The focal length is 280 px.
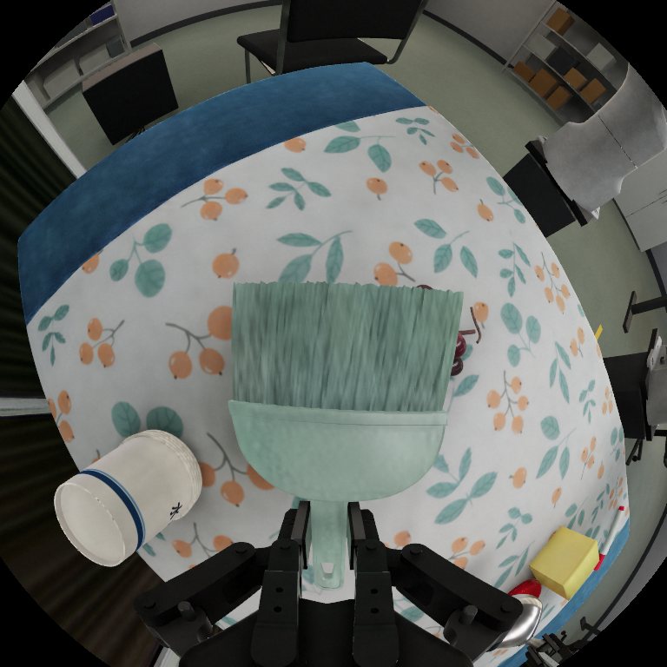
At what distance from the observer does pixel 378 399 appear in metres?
0.129

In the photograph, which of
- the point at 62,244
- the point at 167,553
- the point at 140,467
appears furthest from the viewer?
the point at 62,244

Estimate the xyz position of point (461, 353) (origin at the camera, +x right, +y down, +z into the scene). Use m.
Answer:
(0.097, 0.015, 0.194)

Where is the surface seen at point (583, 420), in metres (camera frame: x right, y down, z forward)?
(0.332, 0.116, 0.248)

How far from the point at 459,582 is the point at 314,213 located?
0.262 m

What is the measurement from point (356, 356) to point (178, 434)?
0.155 meters

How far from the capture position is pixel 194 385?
7.44 inches

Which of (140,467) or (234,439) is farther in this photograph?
(234,439)

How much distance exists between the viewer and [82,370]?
0.560 ft

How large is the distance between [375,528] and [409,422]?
57mm

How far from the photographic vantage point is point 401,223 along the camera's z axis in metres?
0.240

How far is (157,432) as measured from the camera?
0.562ft

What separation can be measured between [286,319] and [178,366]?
11.5cm

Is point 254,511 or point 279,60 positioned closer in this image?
point 254,511

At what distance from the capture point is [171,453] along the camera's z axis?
0.156 meters

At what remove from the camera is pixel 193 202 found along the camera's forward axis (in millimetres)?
210

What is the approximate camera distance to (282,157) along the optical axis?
231 mm
